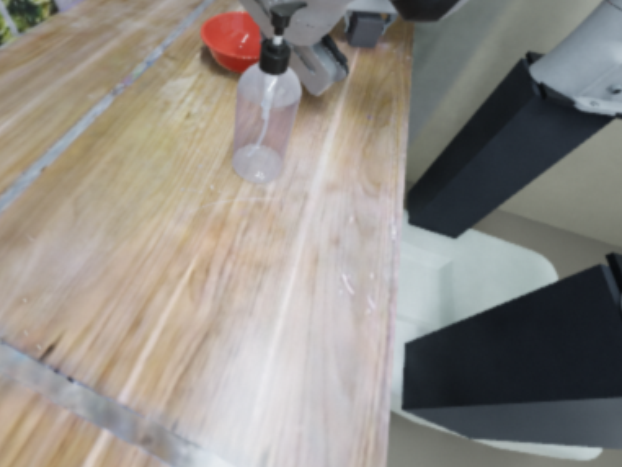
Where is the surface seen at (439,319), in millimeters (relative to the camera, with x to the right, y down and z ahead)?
(304, 200, 996)

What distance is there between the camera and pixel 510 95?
2.451ft

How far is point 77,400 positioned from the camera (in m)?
0.252

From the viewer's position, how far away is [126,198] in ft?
1.119

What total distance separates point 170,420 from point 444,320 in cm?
84.2

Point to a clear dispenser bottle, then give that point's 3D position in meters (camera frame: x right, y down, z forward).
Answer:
[275,115], at (-0.042, -0.126, 0.303)

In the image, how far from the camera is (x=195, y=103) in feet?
1.460

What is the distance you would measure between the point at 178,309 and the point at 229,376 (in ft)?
0.253

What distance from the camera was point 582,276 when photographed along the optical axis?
0.505 metres

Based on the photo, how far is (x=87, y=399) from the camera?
25.5 cm

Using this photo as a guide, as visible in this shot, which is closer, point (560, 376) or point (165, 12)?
point (560, 376)

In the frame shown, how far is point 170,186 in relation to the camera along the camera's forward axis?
1.199 feet

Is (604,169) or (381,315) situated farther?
(604,169)

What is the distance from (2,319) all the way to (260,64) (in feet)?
1.153

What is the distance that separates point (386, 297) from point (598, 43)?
0.605 meters

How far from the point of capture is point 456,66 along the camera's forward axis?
1183mm

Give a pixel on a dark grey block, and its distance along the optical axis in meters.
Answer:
(374,22), 0.584 meters

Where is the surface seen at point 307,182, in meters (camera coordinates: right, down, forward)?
(-0.015, -0.077, 0.428)

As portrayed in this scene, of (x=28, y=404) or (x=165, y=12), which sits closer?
(x=28, y=404)
